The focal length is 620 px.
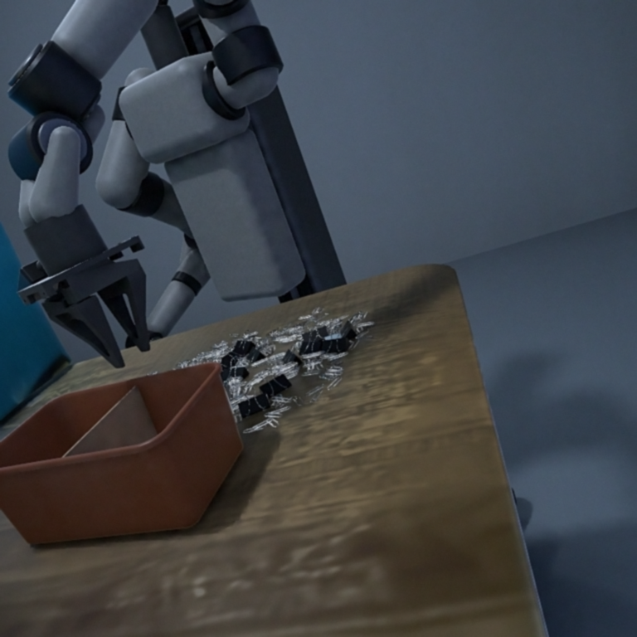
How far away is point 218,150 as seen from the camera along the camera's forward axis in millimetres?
1004

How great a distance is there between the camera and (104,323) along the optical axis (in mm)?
546

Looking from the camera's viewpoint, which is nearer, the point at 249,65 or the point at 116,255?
the point at 116,255

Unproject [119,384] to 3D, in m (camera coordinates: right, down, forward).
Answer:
(-0.197, 0.065, 0.613)

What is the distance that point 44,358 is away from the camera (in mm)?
1022

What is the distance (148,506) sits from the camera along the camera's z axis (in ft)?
1.62

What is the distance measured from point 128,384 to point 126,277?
115 mm

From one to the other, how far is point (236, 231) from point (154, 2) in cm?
47.9

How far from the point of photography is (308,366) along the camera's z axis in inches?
27.95

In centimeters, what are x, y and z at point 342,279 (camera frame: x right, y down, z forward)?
(4.8, -8.0, 126.8)

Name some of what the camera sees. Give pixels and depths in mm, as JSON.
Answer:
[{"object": "black binder clip", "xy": [265, 404], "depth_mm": 654}]

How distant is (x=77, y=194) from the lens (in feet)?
1.77

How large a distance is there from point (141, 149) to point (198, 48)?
203 millimetres

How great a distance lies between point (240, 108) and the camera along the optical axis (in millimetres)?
987

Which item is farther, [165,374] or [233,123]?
[233,123]

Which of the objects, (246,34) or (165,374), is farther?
(246,34)

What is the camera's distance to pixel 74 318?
571 millimetres

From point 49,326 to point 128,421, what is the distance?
561 mm
